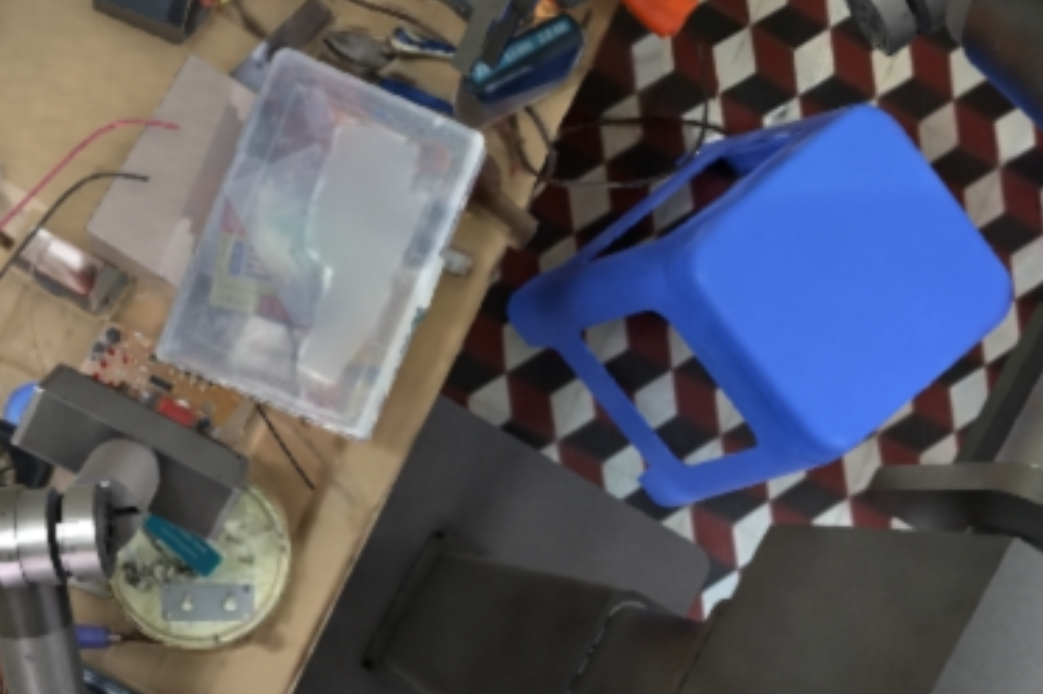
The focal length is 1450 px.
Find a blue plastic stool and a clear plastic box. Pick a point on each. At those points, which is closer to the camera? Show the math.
Blue plastic stool: at (756, 292), depth: about 142.4 cm
Clear plastic box: at (353, 272), depth: about 106.0 cm
Comparison: 106.0 < 142.4
Closer to the camera: clear plastic box
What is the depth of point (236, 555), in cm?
116.3
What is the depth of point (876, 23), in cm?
103.3
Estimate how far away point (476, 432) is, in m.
1.784
